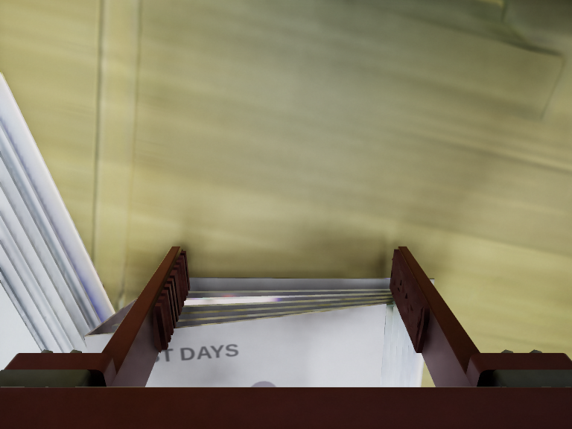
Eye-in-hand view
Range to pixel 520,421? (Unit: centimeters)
8.6 cm
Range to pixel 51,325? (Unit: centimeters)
19.1 cm
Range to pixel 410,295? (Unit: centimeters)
15.5 cm
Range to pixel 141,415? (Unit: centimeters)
8.7 cm
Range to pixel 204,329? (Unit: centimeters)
16.7 cm
